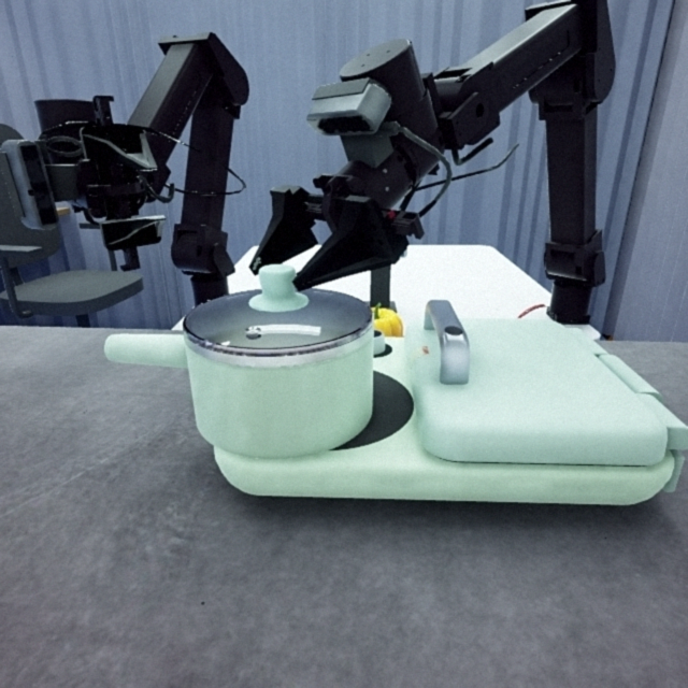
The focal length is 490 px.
**Estimate the true distance between the green small pot at [251, 425] and the clear lid at [241, 315].
Options: 19.0cm | 8.6cm | 12.8cm**
8.6cm

**How far away from the viewer does the green small pot at [251, 425] sit?
Options: 60.2cm | 36.5cm**
36.5cm

**What's the camera-distance offset of the point at [92, 443] beyond the point at [487, 634]?
Options: 33.7cm | 19.3cm**
19.3cm

